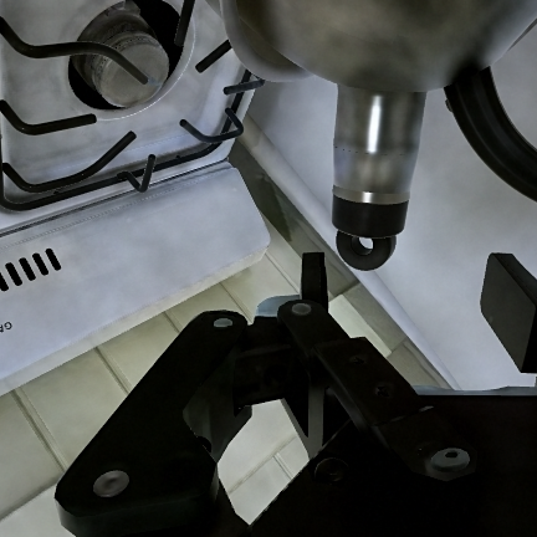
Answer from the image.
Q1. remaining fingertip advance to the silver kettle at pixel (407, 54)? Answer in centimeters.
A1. Roughly 2.4 cm

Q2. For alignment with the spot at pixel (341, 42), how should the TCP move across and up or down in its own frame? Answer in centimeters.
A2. 2.1 cm to the left; 7.2 cm up

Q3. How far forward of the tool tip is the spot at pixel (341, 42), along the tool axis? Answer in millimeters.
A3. Roughly 27 mm

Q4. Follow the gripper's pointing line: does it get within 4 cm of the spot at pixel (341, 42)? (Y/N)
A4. N

